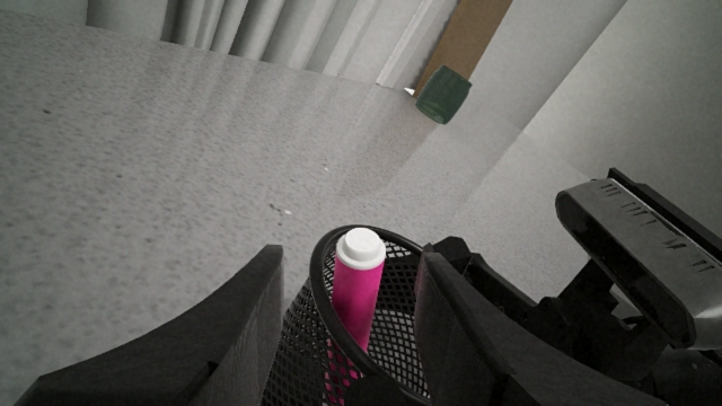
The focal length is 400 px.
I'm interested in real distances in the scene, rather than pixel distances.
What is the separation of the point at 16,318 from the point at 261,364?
5.98 inches

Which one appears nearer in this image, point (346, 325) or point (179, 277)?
point (346, 325)

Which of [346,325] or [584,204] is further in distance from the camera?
[584,204]

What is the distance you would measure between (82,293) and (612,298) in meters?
0.260

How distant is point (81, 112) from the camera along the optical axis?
314 mm

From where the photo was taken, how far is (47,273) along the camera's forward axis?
20.0 centimetres

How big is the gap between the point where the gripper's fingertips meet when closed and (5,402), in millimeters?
145

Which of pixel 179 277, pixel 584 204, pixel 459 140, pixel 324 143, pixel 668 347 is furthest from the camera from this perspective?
pixel 459 140

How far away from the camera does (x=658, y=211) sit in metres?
0.169

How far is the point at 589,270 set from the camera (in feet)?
0.625

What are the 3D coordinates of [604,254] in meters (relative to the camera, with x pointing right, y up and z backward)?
(0.105, -0.022, -0.176)

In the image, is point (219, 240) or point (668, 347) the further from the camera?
point (219, 240)

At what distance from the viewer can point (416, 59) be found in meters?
1.127

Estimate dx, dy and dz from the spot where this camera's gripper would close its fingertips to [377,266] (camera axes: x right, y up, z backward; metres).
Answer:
(0.008, 0.002, -0.002)

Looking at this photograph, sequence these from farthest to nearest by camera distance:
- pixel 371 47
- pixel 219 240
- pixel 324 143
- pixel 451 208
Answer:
pixel 371 47 → pixel 451 208 → pixel 324 143 → pixel 219 240

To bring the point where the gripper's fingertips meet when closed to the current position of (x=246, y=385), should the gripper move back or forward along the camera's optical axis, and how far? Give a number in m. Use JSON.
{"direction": "back", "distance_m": 0.041}

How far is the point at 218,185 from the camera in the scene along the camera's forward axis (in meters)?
0.331

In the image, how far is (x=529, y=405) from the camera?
0.184 feet

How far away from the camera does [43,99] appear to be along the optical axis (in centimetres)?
30.1

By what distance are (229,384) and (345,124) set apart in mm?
586

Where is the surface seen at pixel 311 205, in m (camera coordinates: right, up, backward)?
(-0.046, -0.003, -0.383)

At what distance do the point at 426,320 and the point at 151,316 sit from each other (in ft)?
0.545

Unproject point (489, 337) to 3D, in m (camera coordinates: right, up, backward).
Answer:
(0.024, -0.025, -0.076)

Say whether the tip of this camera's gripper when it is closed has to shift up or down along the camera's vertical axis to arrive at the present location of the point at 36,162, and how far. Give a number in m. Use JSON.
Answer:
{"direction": "up", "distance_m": 0.046}

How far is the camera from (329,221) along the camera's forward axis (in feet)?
1.239

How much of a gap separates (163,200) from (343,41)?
0.680 m

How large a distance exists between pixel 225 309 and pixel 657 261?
15.0 cm
